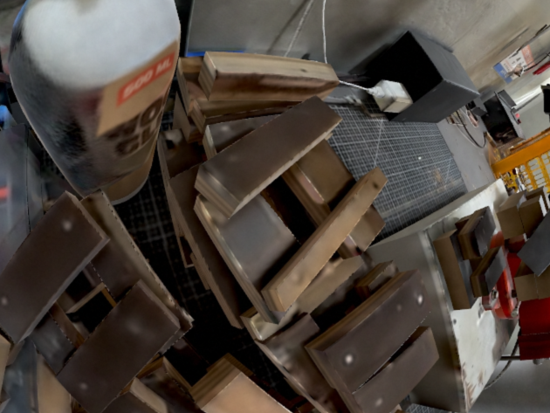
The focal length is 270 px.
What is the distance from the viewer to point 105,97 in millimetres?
71

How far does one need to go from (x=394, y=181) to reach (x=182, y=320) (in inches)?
11.36

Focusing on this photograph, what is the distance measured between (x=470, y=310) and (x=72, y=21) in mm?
314

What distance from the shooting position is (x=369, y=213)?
110 mm

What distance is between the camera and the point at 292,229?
4.96 inches

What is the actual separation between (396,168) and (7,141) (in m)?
0.405

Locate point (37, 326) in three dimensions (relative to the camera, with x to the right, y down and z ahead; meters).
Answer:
(-0.101, 0.051, 0.073)

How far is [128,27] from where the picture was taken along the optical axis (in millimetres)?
61

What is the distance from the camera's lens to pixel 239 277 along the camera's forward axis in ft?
0.292

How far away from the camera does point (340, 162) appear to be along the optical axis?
0.114 meters

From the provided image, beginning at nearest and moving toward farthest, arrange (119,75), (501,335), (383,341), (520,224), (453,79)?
(119,75) → (383,341) → (520,224) → (501,335) → (453,79)

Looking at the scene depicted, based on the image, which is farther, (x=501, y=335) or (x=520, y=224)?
(x=501, y=335)

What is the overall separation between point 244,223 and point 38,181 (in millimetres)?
185

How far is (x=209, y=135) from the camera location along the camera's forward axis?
0.110m

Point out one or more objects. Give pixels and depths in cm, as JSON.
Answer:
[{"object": "black box", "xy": [441, 77], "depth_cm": 25.5}]

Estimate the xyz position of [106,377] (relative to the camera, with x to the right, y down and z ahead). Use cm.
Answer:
(-6.3, 6.4, 7.1)

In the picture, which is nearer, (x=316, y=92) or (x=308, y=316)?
(x=308, y=316)

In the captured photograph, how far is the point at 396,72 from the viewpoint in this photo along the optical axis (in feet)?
1.016
